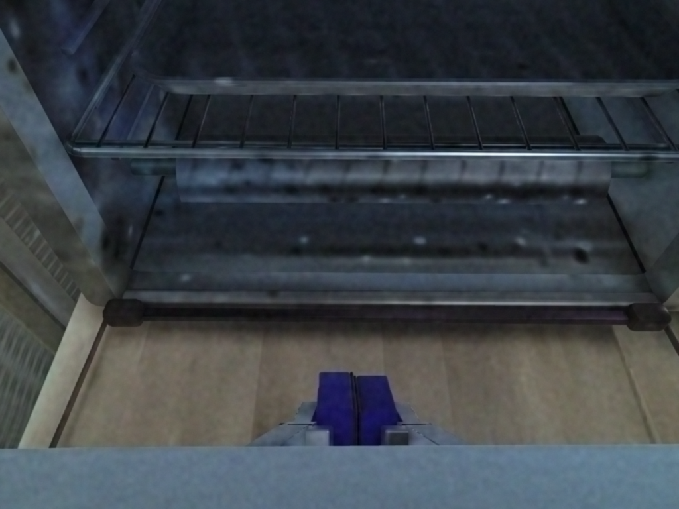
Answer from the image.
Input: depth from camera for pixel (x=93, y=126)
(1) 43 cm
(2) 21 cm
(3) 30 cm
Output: 2
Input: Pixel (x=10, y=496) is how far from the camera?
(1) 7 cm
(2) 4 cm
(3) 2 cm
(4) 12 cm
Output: 1
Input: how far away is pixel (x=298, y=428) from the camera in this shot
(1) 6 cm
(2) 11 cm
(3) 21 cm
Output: 2
